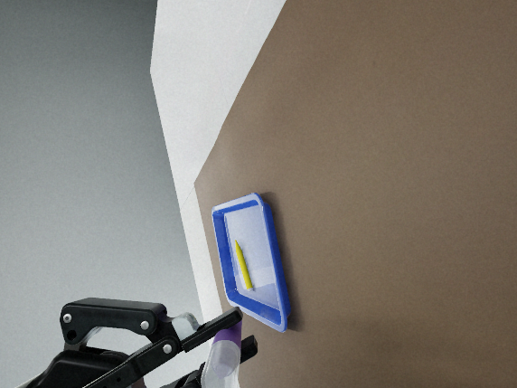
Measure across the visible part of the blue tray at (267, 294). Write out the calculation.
Actual size ≈ 26.5 cm
Opposite edges: (237, 198), (262, 322)
Apparent size = √((262 − 237)² + (322 − 198)²) = 126 px
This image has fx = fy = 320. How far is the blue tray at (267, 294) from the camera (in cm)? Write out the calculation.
Depth = focal length × actual size / apparent size = 320 × 26.5 / 126 = 67.3 cm
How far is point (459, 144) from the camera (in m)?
0.28
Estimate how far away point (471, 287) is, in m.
0.28
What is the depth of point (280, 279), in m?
0.59
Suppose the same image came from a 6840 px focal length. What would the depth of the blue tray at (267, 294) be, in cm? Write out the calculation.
Depth = focal length × actual size / apparent size = 6840 × 26.5 / 126 = 1438.6 cm
